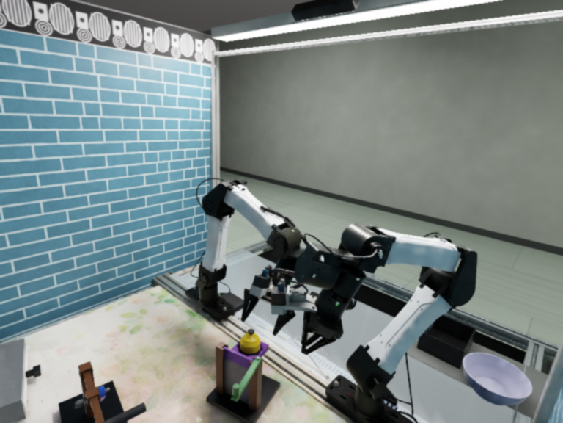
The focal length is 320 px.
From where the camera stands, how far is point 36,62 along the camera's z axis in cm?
85.7

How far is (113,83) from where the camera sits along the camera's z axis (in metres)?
1.01

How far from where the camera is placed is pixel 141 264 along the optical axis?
1246 mm

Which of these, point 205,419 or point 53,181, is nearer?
point 205,419

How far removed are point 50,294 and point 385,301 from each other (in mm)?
1197

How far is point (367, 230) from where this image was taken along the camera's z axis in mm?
580

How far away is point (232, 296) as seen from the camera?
116.7 centimetres

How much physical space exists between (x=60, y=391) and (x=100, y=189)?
0.58 meters

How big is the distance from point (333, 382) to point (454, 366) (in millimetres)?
375

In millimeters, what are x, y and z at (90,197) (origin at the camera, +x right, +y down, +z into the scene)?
(-621, -46, 1046)

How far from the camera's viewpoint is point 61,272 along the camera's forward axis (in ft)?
3.41

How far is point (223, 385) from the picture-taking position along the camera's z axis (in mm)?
762

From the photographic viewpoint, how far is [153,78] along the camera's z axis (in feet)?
3.59

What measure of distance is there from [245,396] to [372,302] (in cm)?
71.1

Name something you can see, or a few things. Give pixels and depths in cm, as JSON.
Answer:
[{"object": "lavender bowl", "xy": [482, 375], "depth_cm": 87.8}, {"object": "purple holder", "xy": [243, 359], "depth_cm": 71.5}]

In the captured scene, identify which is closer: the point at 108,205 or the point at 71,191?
the point at 71,191

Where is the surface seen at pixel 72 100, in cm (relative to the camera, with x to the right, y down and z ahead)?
(-60.9, -32.2, 94.1)

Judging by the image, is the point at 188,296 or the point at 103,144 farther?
the point at 188,296
